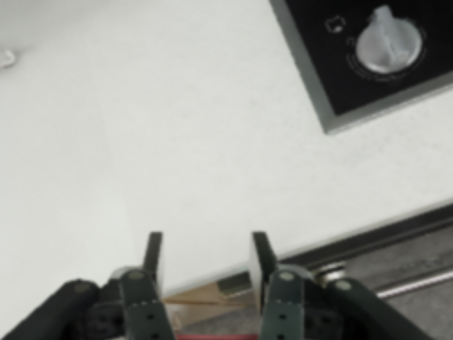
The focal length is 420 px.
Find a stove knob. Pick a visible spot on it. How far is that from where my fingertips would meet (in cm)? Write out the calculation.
Where the fingertips would meet: pixel (207, 249), depth ~ 19.7 cm
Stove knob: pixel (392, 36), depth ~ 27.5 cm
Forward = object depth - fingertip depth = 27.5 - 19.7 = 7.8 cm
Right of the fingertips ~ 12.5 cm
Down from the fingertips ~ -13.3 cm
Distance = sqrt(forward**2 + right**2 + down**2) = sqrt(7.8**2 + 12.5**2 + (-13.3)**2) = 19.8 cm
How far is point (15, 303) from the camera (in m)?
0.35
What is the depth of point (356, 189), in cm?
28.5
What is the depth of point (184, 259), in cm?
31.2
